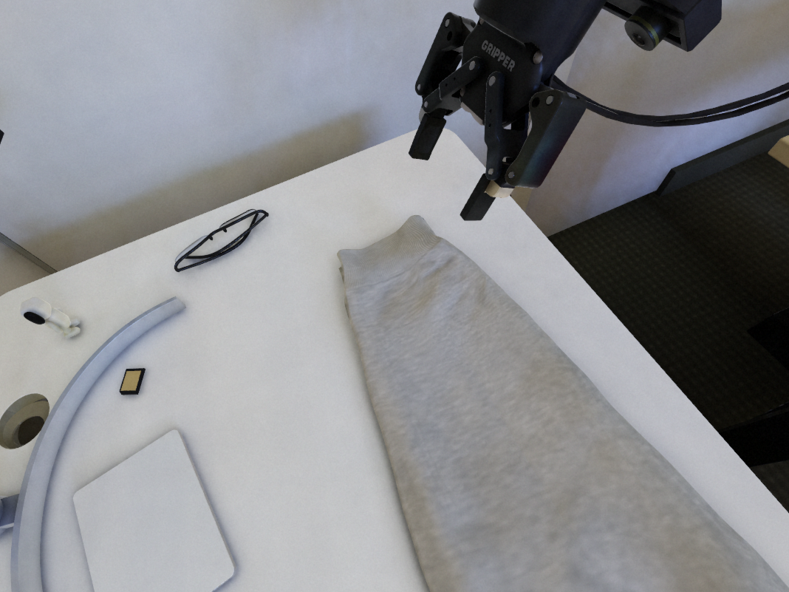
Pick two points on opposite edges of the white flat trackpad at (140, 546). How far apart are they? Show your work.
Physical size ≈ 12.0 cm
Edge pixels: (89, 568), (215, 516)
Size in pixels = √((215 − 89)² + (568 − 516)²) = 136 px
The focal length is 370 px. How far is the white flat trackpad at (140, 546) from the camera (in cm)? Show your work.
Depth = focal length × physical size / size in pixels = 370 × 12.0 / 136 = 32.6 cm
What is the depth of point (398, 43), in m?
0.64
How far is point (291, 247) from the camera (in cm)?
49.7
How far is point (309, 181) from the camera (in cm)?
55.1
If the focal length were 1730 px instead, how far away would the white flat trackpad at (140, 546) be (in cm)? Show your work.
Depth = focal length × physical size / size in pixels = 1730 × 12.0 / 136 = 152.6 cm
